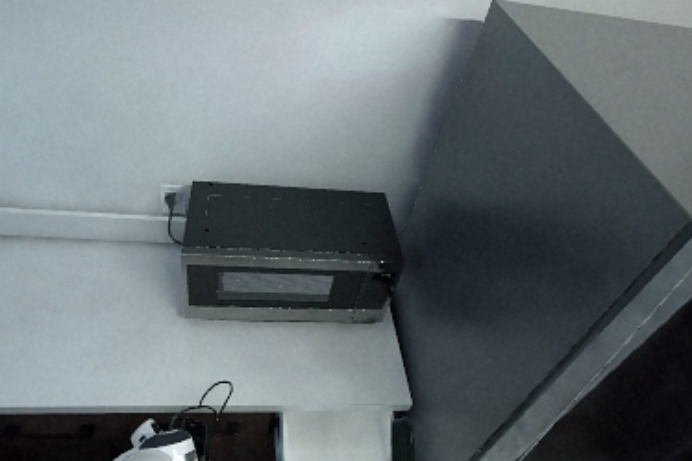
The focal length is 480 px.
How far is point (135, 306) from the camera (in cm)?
145.7
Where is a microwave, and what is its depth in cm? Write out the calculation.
Pixel: (354, 276)
Edge pixels: (181, 249), (402, 258)
Size in pixels = sqrt((402 - 181)**2 + (258 - 249)**2) = 221 px
Actual size ~ 59.8 cm
Depth = focal length * actual size / size in pixels = 480 * 59.8 / 221 = 129.9 cm
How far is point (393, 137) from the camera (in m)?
1.46
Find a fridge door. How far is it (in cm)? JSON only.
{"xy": [670, 426], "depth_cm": 78.2}
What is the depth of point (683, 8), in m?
1.26
